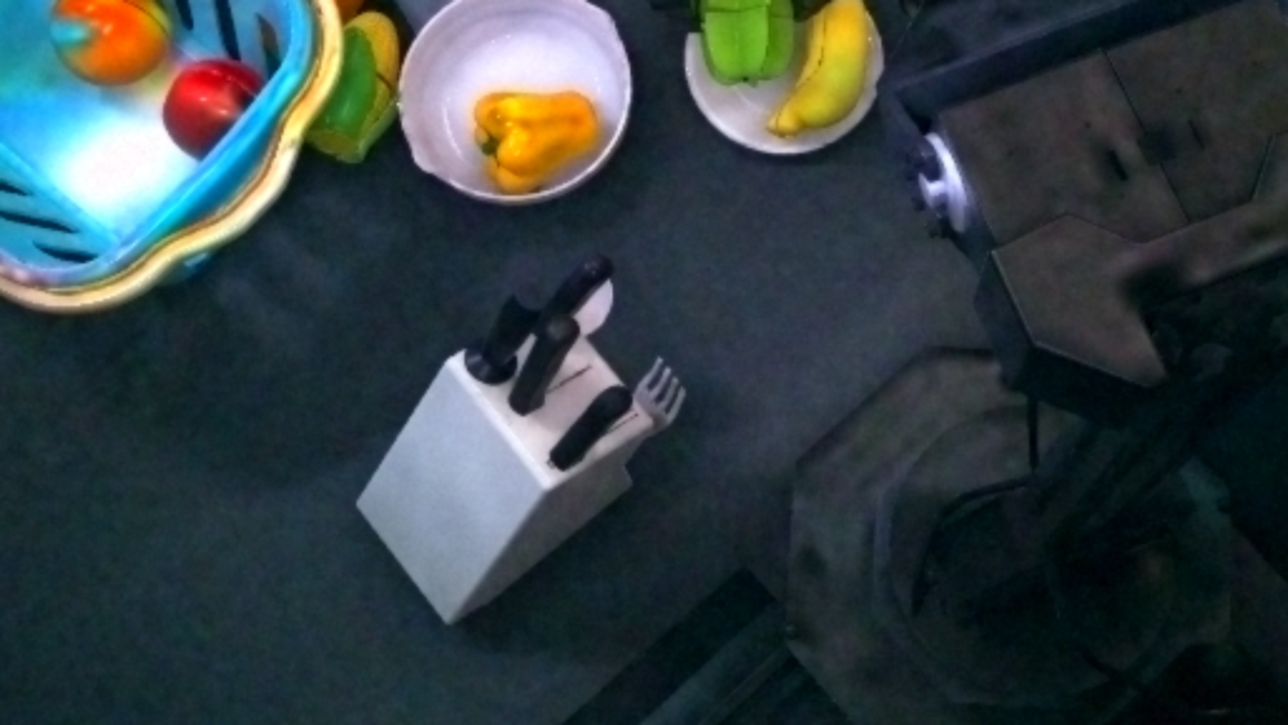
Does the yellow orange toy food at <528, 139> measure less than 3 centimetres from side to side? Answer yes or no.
no

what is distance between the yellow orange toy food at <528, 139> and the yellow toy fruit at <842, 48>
~16.1 centimetres

